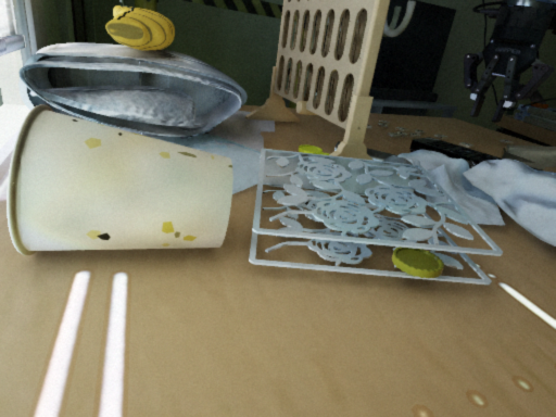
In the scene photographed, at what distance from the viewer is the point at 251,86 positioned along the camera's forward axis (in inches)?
91.31

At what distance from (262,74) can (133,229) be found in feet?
7.450

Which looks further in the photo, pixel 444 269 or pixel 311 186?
pixel 311 186

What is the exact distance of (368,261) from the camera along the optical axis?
26.3cm

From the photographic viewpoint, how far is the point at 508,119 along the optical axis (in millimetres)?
1025

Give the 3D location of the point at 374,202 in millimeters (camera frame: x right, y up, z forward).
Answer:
(71, 4, 272)

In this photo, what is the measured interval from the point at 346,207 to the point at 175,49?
212.2cm

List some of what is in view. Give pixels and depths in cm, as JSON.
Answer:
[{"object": "patterned paper cup", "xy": [156, 200], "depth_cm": 20.3}, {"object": "yellow banana pouch", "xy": [139, 35], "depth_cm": 42.6}, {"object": "openwork rose panel", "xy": [287, 171], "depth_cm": 36.1}, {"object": "crumpled napkin", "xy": [522, 198], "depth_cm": 36.1}, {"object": "yellow disc", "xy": [427, 264], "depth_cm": 23.9}]

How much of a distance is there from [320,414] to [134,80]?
0.440m

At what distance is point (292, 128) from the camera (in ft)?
2.007

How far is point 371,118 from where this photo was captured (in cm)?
79.3

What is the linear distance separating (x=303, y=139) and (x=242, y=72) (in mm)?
1876

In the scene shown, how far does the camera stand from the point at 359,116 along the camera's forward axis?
40.0cm

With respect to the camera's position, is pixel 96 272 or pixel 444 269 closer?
pixel 96 272

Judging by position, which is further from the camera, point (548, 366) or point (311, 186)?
point (311, 186)

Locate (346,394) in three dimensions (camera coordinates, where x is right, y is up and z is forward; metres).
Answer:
(0.030, -0.081, 0.160)

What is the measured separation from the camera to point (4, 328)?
169 millimetres

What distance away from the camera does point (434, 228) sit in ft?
0.808
